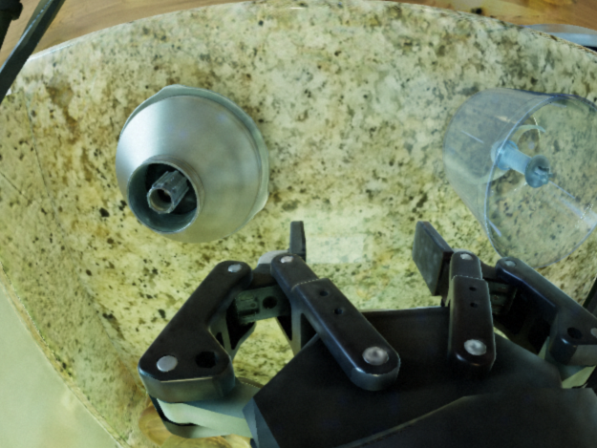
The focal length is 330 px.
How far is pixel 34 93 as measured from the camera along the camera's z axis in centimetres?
24.3

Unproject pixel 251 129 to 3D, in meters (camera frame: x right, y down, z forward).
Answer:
(-0.036, -0.072, 0.242)

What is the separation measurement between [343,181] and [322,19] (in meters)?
0.143

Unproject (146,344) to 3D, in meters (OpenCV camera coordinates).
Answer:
(-0.215, 0.169, 0.407)

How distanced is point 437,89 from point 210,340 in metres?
0.267

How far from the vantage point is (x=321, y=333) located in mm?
80

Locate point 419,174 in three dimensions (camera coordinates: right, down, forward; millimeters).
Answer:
(113, -47, 288)

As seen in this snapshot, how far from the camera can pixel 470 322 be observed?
2.95 inches

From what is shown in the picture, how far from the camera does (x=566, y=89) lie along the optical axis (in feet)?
0.773

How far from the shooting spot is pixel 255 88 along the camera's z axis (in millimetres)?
254

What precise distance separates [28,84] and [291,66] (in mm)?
277

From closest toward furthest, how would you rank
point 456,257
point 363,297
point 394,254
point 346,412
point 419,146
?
1. point 346,412
2. point 456,257
3. point 419,146
4. point 394,254
5. point 363,297

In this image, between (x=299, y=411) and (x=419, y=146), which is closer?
(x=299, y=411)

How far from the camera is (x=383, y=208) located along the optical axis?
30.5 cm

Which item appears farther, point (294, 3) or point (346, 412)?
point (294, 3)

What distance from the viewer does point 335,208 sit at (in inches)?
12.04

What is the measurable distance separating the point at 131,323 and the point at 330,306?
0.398 metres

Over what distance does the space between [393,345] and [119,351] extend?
47.9 cm

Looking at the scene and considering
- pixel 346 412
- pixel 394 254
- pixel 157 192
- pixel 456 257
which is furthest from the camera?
pixel 394 254

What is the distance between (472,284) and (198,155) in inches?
7.23

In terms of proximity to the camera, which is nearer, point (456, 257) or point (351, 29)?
point (456, 257)

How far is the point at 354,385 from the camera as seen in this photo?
2.62 inches

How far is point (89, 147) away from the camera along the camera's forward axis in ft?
0.900
